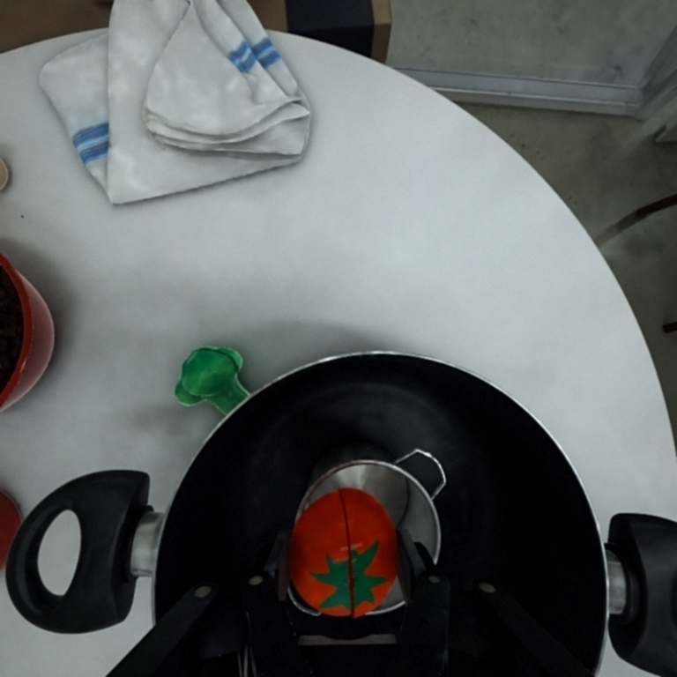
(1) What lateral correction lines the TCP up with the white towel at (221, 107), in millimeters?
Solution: Left: 105 mm
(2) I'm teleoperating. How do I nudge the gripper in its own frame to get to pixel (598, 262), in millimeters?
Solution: Right: 245 mm, up: 198 mm, forward: 100 mm
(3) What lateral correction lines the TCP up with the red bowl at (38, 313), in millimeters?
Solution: Left: 235 mm
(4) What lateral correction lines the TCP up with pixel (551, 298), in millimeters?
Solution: Right: 197 mm
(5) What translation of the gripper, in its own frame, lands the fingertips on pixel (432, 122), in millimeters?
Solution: Right: 90 mm, up: 339 mm, forward: 92 mm
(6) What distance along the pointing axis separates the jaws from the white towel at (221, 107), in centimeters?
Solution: 6.1 cm
